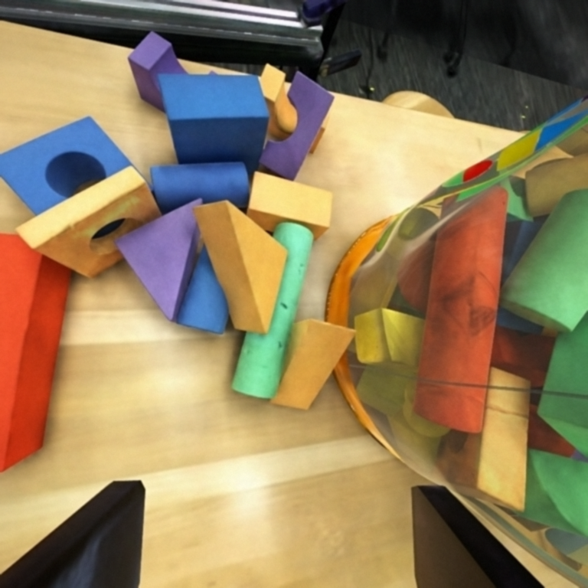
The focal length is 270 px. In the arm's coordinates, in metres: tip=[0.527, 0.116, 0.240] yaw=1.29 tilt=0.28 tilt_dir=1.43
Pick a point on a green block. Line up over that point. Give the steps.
Green block: pixel (255, 377)
Going straight down, the gripper lands at: (235, 389)
Error right in the picture ≈ 0.015 m
Error up in the picture ≈ 0.010 m
Picture right, in the arm's axes = (cos(yaw), sin(yaw)) = (cos(1.29), sin(1.29)) = (0.277, 0.961)
Picture up, in the arm's axes = (-sin(yaw), cos(yaw)) = (-0.961, 0.277)
Move = error right · picture right + error up · picture up = 0.015 · (0.277, 0.961) + 0.010 · (-0.961, 0.277) = (-0.005, 0.017) m
Target = tip + move = (0.527, 0.116) + (-0.005, 0.017) = (0.522, 0.133) m
Length of the move = √((-0.005)² + 0.017²) = 0.018 m
Lined up before moving (within 0.02 m)? 0.018 < 0.02, so yes
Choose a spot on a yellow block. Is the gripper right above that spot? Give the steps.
Yellow block: pixel (368, 339)
Going straight down, the gripper lands at: (235, 389)
Error right in the picture ≈ 0.098 m
Error up in the picture ≈ 0.040 m
Picture right, in the arm's axes = (cos(yaw), sin(yaw)) = (cos(1.29), sin(1.29)) = (0.277, 0.961)
Picture up, in the arm's axes = (-sin(yaw), cos(yaw)) = (-0.961, 0.277)
Move = error right · picture right + error up · picture up = 0.098 · (0.277, 0.961) + 0.040 · (-0.961, 0.277) = (-0.011, 0.105) m
Target = tip + move = (0.527, 0.116) + (-0.011, 0.105) = (0.516, 0.221) m
Length of the move = √((-0.011)² + 0.105²) = 0.106 m
Lined up (within 0.02 m)? 0.106 ≥ 0.02, so no
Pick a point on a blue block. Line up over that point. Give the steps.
Blue block: pixel (204, 105)
Going straight down, the gripper lands at: (235, 389)
Error right in the picture ≈ -0.032 m
Error up in the picture ≈ 0.207 m
Picture right, in the arm's axes = (cos(yaw), sin(yaw)) = (cos(1.29), sin(1.29)) = (0.277, 0.961)
Picture up, in the arm's axes = (-sin(yaw), cos(yaw)) = (-0.961, 0.277)
Move = error right · picture right + error up · picture up = -0.032 · (0.277, 0.961) + 0.207 · (-0.961, 0.277) = (-0.208, 0.027) m
Target = tip + move = (0.527, 0.116) + (-0.208, 0.027) = (0.319, 0.143) m
Length of the move = √((-0.208)² + 0.027²) = 0.210 m
Lined up before moving (within 0.02 m)? 0.210 ≥ 0.02, so no
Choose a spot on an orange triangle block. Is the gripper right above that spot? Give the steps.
Orange triangle block: pixel (249, 251)
Going straight down, the gripper lands at: (235, 389)
Error right in the picture ≈ 0.004 m
Error up in the picture ≈ 0.102 m
Picture right, in the arm's axes = (cos(yaw), sin(yaw)) = (cos(1.29), sin(1.29)) = (0.277, 0.961)
Picture up, in the arm's axes = (-sin(yaw), cos(yaw)) = (-0.961, 0.277)
Move = error right · picture right + error up · picture up = 0.004 · (0.277, 0.961) + 0.102 · (-0.961, 0.277) = (-0.097, 0.032) m
Target = tip + move = (0.527, 0.116) + (-0.097, 0.032) = (0.430, 0.148) m
Length of the move = √((-0.097)² + 0.032²) = 0.102 m
Lined up (within 0.02 m)? 0.102 ≥ 0.02, so no
